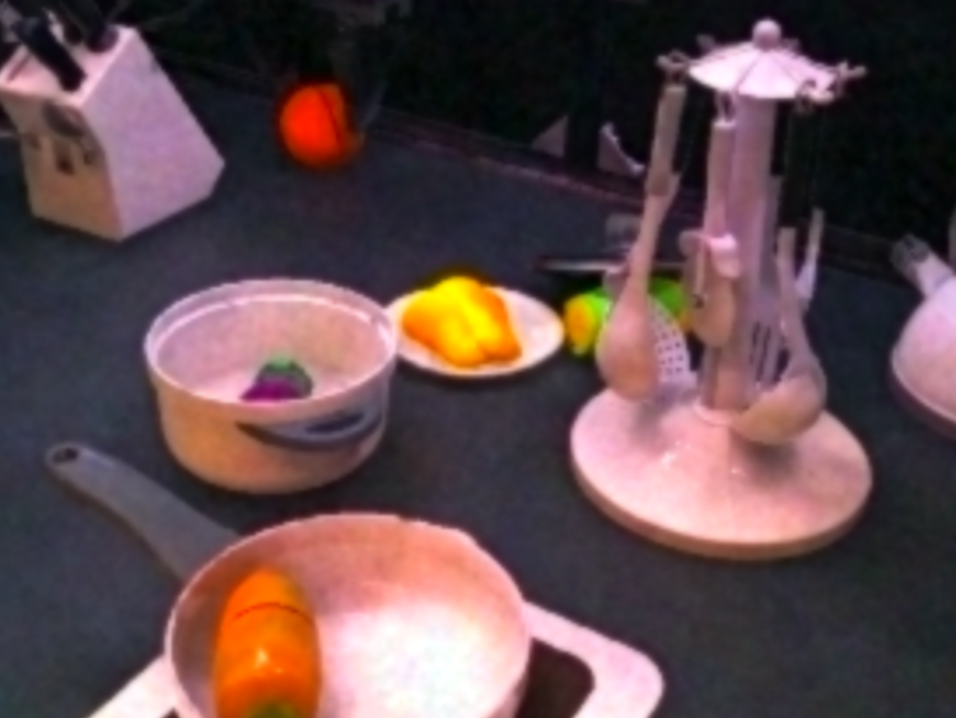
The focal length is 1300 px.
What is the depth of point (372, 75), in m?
0.88
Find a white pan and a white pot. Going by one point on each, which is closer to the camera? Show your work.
White pan: at (442, 646), depth ≈ 45.5 cm
White pot: at (306, 316), depth ≈ 65.7 cm
Comparison: 45.5 < 65.7
Closer to the camera: white pan
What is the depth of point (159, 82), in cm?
80.3
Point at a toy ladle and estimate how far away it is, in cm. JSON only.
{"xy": [796, 397], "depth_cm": 55.1}
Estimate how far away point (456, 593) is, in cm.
46.5
